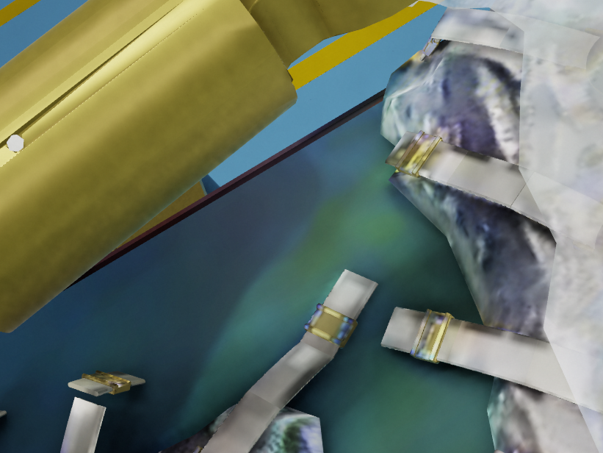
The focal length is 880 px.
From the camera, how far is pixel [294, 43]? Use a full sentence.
Judging by eye, pixel [294, 43] is 0.203 metres from the camera.
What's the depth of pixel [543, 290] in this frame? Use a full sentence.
The distance from the camera to pixel [543, 290] is 0.322 metres.
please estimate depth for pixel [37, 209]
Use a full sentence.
The distance from the camera to pixel [37, 209] is 0.186 metres.
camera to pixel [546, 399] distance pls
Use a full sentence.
The depth at pixel [546, 399] is 0.303 metres.
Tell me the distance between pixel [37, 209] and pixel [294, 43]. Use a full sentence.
The vector from pixel [37, 209] to pixel [294, 43] has a length of 0.068 metres.
